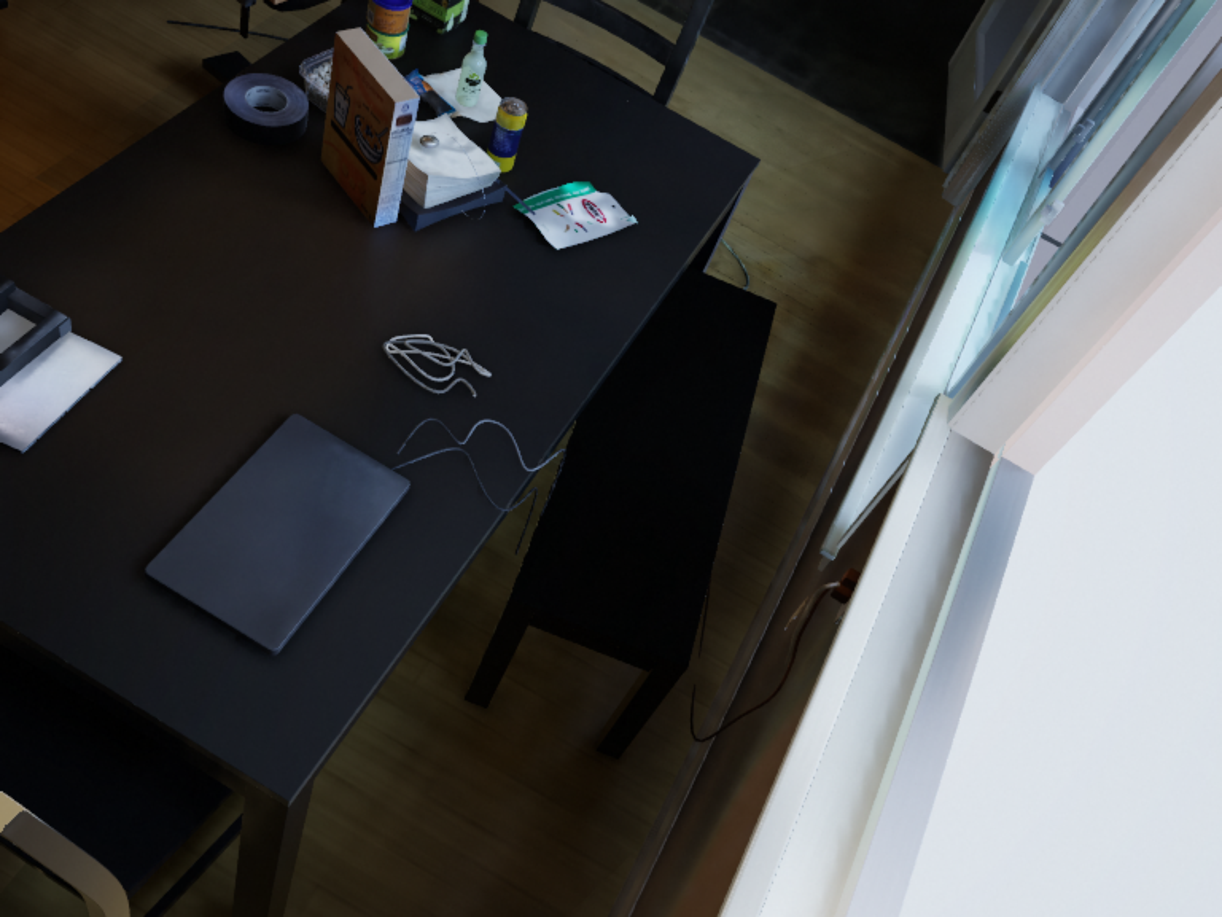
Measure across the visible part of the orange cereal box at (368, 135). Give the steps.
Physical span ≈ 29.7 cm
Edge pixels: (360, 209), (379, 49)
Span in pixels = √((379 − 360)² + (209 − 49)²) = 161 px
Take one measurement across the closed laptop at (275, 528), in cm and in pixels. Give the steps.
Physical span ≈ 22.3 cm
Edge pixels: (222, 486), (337, 577)
Span in pixels = √((337 − 222)² + (577 − 486)²) = 147 px
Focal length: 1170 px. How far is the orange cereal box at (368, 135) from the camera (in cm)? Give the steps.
Depth = focal length × physical span / span in pixels = 1170 × 29.7 / 161 = 215.8 cm
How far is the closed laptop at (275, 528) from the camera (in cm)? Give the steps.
Depth = focal length × physical span / span in pixels = 1170 × 22.3 / 147 = 177.5 cm
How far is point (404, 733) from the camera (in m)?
2.392
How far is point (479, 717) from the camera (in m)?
2.460
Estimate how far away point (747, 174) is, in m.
2.587
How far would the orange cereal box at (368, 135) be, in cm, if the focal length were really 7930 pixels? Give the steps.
Depth = focal length × physical span / span in pixels = 7930 × 29.7 / 161 = 1462.9 cm
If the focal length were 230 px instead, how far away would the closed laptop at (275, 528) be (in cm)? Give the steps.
Depth = focal length × physical span / span in pixels = 230 × 22.3 / 147 = 34.9 cm
